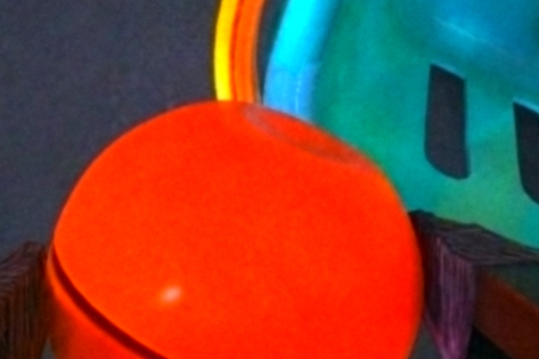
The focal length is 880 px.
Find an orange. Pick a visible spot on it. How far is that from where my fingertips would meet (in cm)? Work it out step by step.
Where the fingertips would meet: pixel (226, 247), depth ≈ 14.8 cm
Orange: pixel (302, 313), depth ≈ 11.2 cm
Ahead = object depth - fingertip depth = 11.2 - 14.8 = -3.6 cm
Right of the fingertips ≈ 1.0 cm
Down from the fingertips ≈ 0.7 cm
Straight-line distance = √(ahead² + right² + down²) = √((-3.6)² + 1.0² + 0.7²) = 3.8 cm
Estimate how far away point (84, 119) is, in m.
0.339
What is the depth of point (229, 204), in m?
0.113
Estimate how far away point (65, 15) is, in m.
0.322
